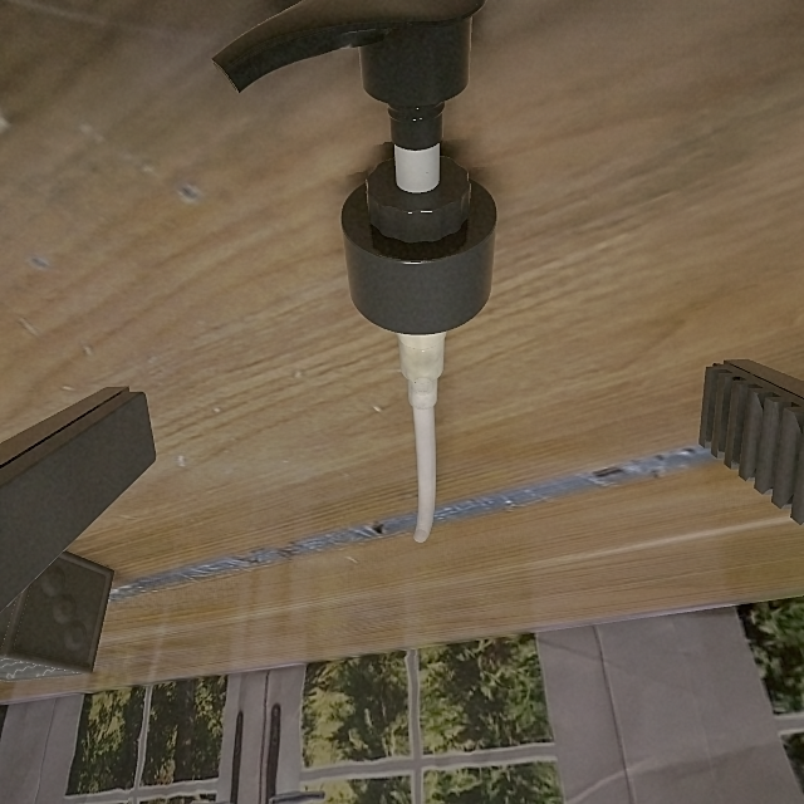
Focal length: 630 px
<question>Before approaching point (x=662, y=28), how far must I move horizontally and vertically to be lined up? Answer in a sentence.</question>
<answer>Move 4.1 cm right and 6.0 cm up to align with point (x=662, y=28).</answer>
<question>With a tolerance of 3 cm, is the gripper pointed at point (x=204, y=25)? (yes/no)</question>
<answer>no</answer>
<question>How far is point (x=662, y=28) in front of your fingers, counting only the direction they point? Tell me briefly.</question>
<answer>Something like 3.0 cm.</answer>
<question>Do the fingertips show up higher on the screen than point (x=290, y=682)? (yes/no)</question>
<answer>Yes.</answer>
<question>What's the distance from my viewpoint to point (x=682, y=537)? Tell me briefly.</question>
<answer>Depth: 32.8 cm.</answer>
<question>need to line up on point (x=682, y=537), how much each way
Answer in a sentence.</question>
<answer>14.0 cm right and 13.2 cm down should do it.</answer>
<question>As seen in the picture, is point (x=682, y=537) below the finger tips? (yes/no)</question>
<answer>Yes.</answer>
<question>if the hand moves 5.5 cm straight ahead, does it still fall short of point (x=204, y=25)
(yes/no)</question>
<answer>no</answer>
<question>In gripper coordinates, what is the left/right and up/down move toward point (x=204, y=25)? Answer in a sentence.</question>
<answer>In the gripper frame, pointing the fingers straight at point (x=204, y=25) calls for a shift of 3.7 cm left and 5.9 cm up.</answer>
